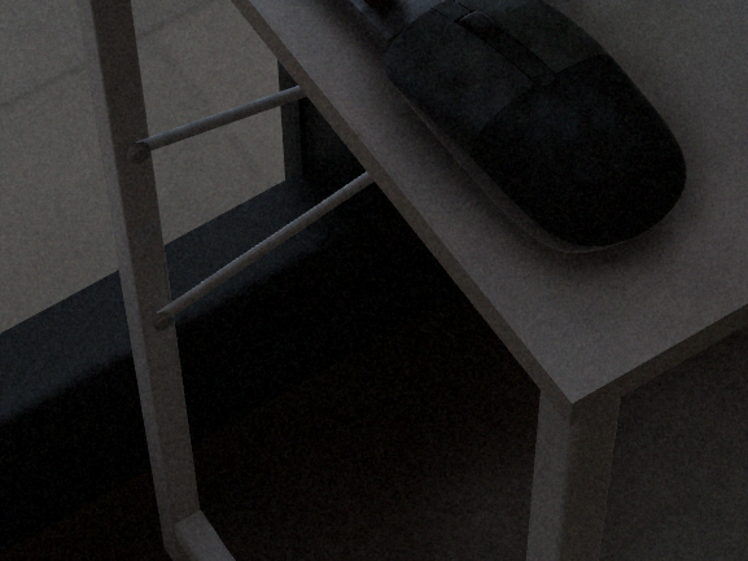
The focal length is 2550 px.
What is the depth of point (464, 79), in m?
0.841
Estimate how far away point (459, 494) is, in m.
1.624
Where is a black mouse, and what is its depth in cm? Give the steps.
Pixel: (534, 136)
Edges: (470, 177), (611, 56)
Span in pixels = √((611 - 470)² + (177 - 56)²) = 186 px
True span ≈ 6.1 cm
Depth = focal length · true span / span in pixels = 2550 · 6.1 / 186 = 83.6 cm
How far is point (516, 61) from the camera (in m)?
0.840
